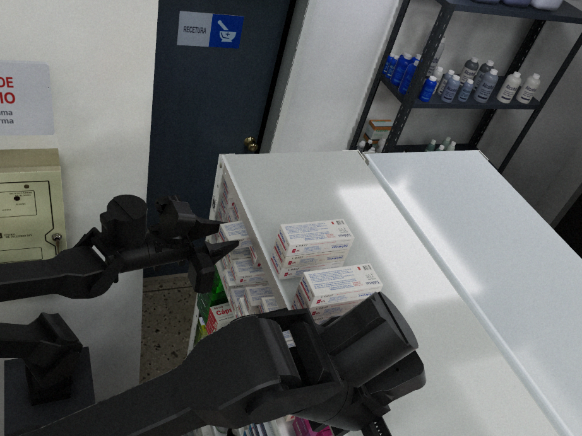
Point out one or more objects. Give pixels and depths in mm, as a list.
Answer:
- white medicine carton (300, 238): 765 mm

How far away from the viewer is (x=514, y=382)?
29.76 inches

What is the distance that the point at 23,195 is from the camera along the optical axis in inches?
45.35

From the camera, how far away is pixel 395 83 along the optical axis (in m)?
2.483

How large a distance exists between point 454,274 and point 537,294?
0.507 feet

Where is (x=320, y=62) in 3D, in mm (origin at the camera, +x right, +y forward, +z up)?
(138, 2479, 734)

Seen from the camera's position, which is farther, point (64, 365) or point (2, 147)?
point (2, 147)

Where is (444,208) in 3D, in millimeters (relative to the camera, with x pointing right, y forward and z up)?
(305, 1043, 19)

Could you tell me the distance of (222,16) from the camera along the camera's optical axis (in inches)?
90.29

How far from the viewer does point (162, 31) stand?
2.250 m

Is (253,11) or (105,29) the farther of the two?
(253,11)

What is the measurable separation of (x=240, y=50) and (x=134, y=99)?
1353mm

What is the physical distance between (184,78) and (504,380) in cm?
206.1

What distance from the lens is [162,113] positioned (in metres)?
2.524

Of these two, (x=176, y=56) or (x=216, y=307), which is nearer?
(x=216, y=307)

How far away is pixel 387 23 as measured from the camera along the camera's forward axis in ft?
8.084

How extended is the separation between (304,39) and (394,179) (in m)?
1.476

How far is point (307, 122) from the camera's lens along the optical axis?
270.6cm
